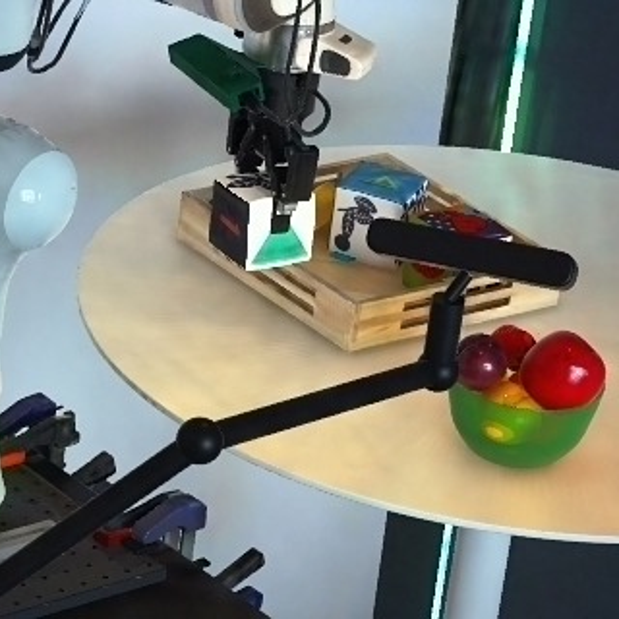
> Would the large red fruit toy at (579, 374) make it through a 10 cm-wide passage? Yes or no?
yes
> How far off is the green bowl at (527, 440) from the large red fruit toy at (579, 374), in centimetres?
8 cm
